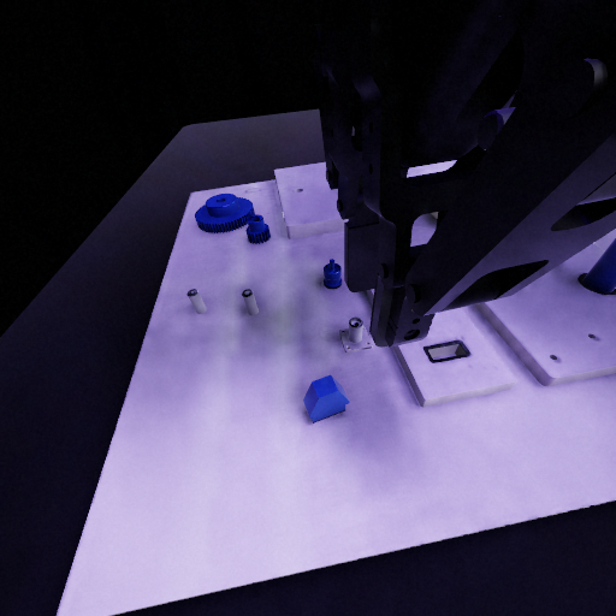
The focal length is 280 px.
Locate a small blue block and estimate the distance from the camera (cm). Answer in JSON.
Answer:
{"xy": [321, 392], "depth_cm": 12.8}

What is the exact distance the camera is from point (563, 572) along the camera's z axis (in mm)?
105

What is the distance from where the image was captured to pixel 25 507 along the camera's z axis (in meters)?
0.136

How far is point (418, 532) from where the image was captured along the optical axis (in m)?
0.112

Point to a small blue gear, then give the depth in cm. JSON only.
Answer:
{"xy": [256, 236], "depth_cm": 26.6}

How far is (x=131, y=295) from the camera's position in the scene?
244 mm

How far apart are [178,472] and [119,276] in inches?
8.06

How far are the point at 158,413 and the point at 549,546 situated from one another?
186 mm

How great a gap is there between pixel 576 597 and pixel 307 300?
0.594 feet

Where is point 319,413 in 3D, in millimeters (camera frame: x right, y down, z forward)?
(5, 50, 136)

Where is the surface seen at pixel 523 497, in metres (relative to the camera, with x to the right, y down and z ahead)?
(0.089, 0.078, 0.117)

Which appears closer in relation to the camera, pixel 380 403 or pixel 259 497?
pixel 259 497

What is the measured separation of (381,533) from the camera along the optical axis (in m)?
0.112

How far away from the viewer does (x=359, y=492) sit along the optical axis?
4.83 inches

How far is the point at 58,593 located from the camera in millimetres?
113

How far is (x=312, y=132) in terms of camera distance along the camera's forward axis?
544 mm

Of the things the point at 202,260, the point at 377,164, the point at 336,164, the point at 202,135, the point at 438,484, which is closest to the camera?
the point at 377,164

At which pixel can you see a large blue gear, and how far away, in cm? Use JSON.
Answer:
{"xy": [212, 214], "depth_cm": 29.4}

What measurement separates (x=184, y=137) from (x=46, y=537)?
0.678 m

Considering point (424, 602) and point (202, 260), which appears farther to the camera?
point (202, 260)

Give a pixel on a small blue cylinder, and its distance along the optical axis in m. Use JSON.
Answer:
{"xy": [329, 271], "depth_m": 0.210}
